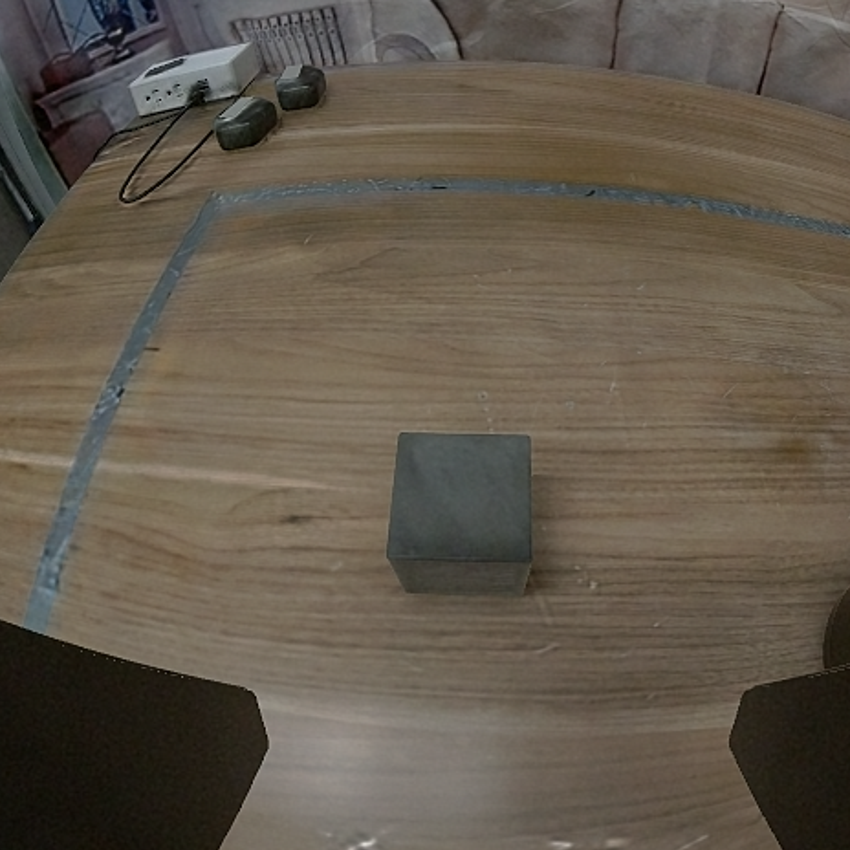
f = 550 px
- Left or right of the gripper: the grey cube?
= left
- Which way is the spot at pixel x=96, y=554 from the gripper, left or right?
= left
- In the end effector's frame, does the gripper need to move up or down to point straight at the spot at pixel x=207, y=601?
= down
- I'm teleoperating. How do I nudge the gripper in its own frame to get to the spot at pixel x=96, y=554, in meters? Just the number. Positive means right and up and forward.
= [-0.209, -0.055, 0.154]
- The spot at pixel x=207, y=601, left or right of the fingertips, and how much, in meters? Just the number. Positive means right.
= -0.134
